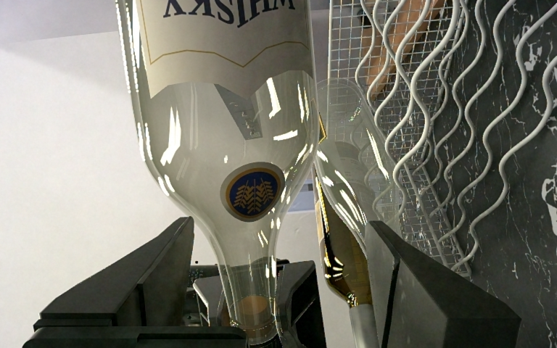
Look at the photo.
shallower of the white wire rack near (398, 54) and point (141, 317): Point (141, 317)
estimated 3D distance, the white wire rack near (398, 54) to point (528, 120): 5 inches
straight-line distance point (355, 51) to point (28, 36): 33 inches
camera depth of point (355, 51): 39 inches
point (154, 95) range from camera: 6 inches
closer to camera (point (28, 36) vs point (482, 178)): Point (482, 178)
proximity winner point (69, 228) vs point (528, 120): Point (528, 120)
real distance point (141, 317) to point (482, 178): 16 inches
